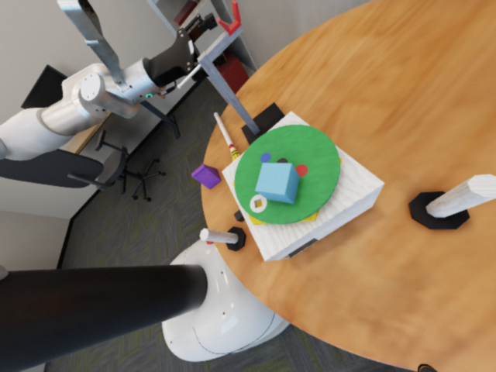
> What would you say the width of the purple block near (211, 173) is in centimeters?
roughly 5.5 centimeters
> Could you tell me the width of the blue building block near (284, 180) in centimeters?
roughly 3.8 centimeters
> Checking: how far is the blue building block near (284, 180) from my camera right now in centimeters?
roughly 13.5 centimeters
